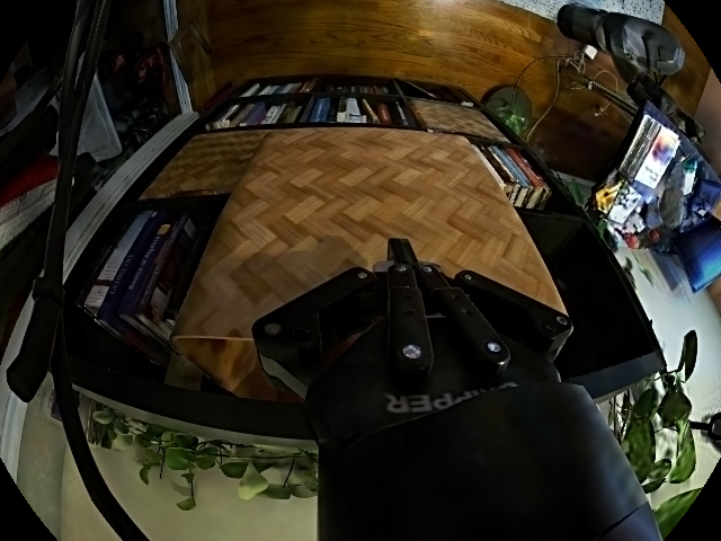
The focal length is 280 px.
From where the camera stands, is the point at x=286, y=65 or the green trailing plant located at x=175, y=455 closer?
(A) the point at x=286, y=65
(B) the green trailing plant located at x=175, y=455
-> (B) the green trailing plant located at x=175, y=455
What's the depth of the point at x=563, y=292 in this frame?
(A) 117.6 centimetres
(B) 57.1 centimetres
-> (B) 57.1 centimetres
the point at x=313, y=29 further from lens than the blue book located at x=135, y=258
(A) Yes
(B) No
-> (A) Yes
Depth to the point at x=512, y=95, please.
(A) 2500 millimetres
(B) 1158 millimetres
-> (B) 1158 millimetres
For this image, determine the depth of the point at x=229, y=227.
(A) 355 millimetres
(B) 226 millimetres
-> (B) 226 millimetres
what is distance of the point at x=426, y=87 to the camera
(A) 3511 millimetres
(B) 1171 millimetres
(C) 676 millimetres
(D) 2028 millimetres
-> (B) 1171 millimetres
